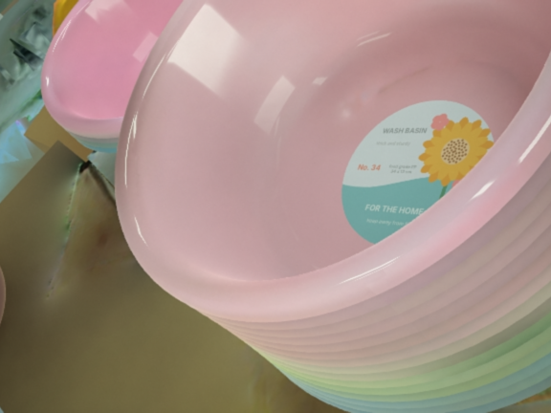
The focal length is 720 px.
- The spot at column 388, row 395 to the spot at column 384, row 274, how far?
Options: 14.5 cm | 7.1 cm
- 14.5 cm
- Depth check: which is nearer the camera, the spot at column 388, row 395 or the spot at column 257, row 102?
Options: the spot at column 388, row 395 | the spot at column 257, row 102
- the spot at column 388, row 395
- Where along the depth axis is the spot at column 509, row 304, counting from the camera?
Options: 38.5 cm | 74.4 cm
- 38.5 cm
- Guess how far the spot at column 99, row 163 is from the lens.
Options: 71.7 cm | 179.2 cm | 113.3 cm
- 113.3 cm
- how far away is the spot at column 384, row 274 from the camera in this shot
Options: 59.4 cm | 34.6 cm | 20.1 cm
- 34.6 cm
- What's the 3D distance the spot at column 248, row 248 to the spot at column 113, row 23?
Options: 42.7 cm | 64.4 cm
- 64.4 cm
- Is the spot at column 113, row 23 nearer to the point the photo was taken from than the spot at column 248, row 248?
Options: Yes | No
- No
